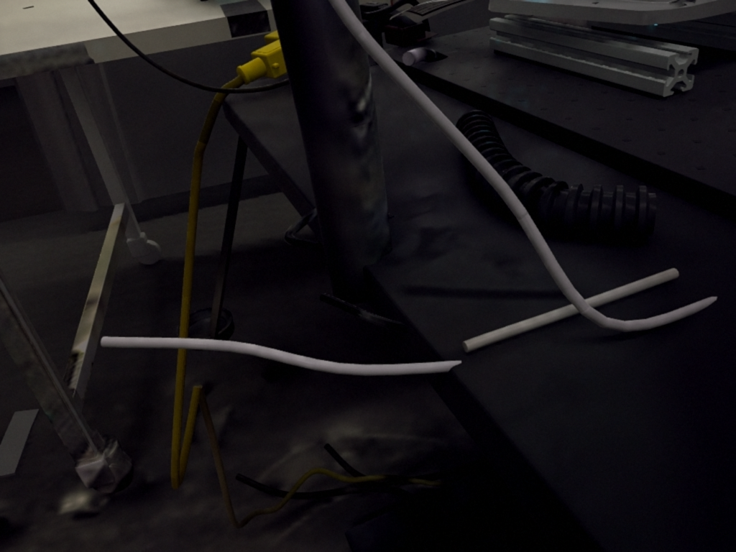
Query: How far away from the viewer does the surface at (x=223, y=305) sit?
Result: 156 centimeters
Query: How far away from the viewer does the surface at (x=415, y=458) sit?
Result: 107 centimeters
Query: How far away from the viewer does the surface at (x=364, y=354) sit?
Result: 133 centimeters
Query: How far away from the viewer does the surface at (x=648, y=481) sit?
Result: 17 centimeters
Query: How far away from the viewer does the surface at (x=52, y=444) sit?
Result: 121 centimeters
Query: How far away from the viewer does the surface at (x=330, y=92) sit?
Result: 24 centimeters
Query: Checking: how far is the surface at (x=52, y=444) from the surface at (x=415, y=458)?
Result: 75 centimeters
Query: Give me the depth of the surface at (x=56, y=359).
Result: 145 centimeters
